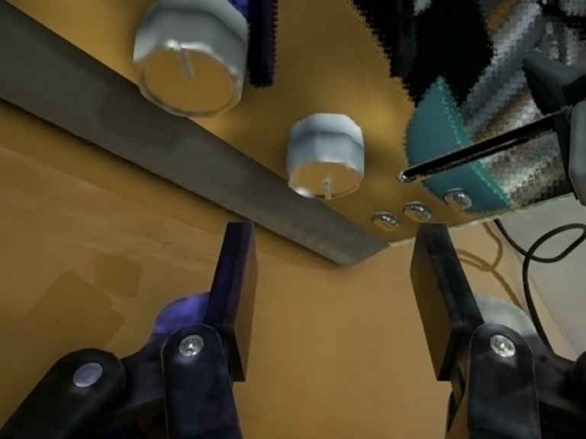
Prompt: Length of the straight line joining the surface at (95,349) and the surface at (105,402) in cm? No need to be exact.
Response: 1

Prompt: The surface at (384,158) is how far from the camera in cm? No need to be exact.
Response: 16

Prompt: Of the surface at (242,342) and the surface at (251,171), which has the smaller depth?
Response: surface at (242,342)

